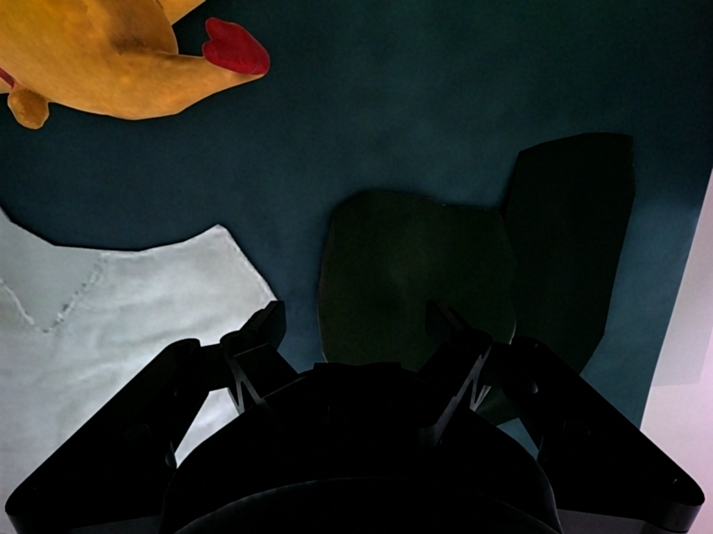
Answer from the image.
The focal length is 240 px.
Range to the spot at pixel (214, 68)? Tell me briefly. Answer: Roughly 11.8 cm.
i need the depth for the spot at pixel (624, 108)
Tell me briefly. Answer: The spot at pixel (624, 108) sits about 15.7 cm away.
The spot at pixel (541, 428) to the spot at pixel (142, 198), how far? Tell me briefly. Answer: Roughly 27.0 cm.
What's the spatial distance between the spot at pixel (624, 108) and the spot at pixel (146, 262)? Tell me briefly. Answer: I get 35.6 cm.
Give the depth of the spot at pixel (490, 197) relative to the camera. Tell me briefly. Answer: The depth is 17.5 cm.
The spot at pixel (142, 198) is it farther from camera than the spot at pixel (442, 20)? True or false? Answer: True
